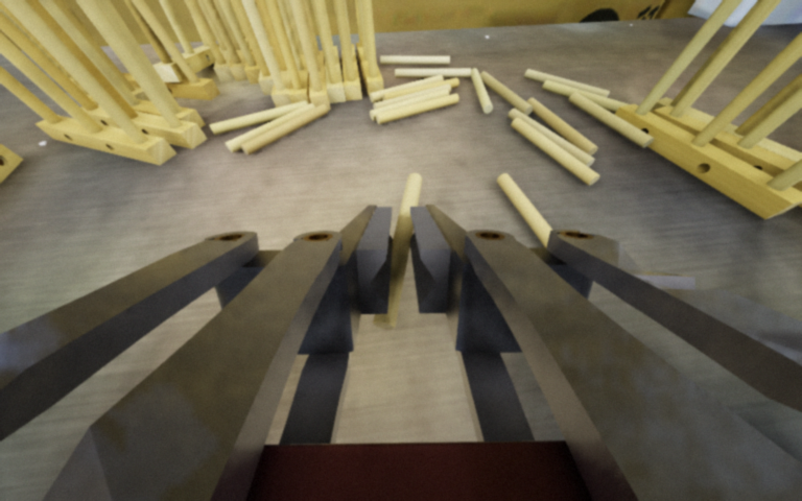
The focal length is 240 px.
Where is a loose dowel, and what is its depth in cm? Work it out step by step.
Position in the image: (266, 115)
Opposite edges: (212, 130), (302, 107)
Size in the image = √((302 - 212)² + (130 - 107)²) = 93 px
Physical size ≈ 8.6 cm
Distance = focal length · physical size / size in the image = 240 · 8.6 / 93 = 22.2 cm
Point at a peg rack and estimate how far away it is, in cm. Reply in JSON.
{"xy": [669, 139], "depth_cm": 19.8}
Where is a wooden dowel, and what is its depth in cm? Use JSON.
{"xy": [557, 122], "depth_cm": 22.5}
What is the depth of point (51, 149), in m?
0.222
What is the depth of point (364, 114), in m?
0.253
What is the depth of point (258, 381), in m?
0.018
